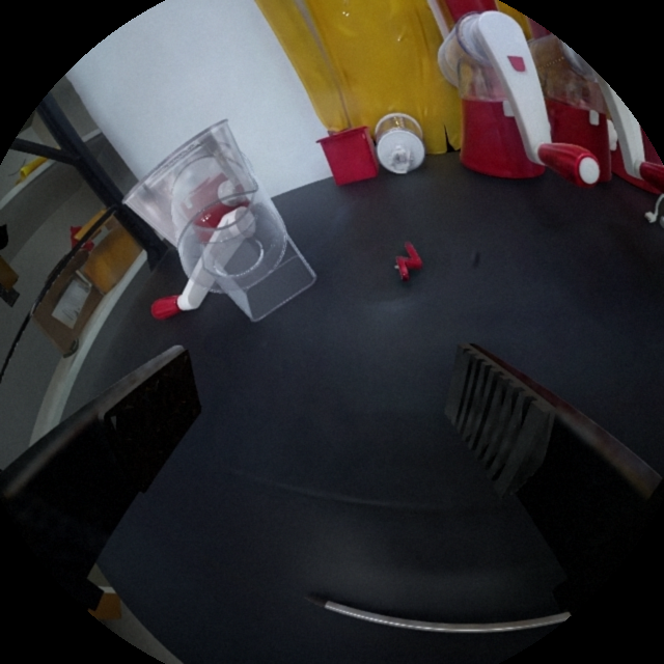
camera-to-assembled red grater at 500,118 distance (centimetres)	14.9
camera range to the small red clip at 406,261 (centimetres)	17.3
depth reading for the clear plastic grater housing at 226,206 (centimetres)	11.2
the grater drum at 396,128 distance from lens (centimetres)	22.1
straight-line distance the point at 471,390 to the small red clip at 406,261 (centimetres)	13.1
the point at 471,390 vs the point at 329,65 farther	point at 329,65
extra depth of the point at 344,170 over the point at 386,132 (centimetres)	6.6
